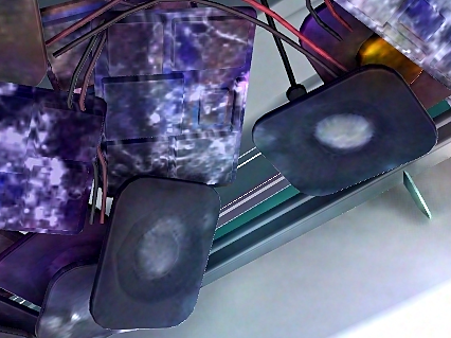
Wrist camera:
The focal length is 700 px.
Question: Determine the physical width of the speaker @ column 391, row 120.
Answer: approx. 48 millimeters

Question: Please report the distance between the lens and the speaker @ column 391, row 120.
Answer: approx. 198 millimeters

